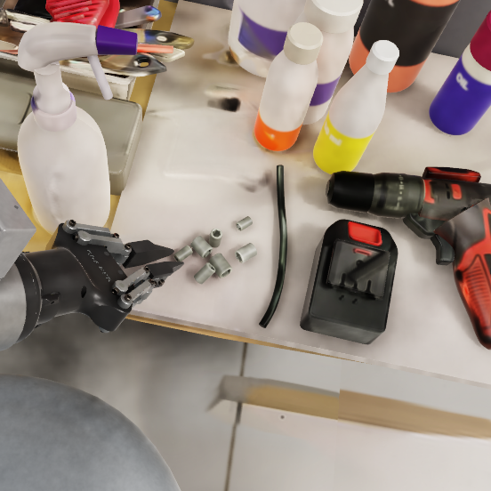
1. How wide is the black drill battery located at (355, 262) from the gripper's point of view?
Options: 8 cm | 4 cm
8 cm
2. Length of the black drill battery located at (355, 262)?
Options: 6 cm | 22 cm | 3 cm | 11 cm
11 cm
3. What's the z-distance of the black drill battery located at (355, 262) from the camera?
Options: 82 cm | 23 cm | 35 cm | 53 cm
53 cm
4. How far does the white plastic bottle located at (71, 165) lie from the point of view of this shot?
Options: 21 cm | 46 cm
46 cm
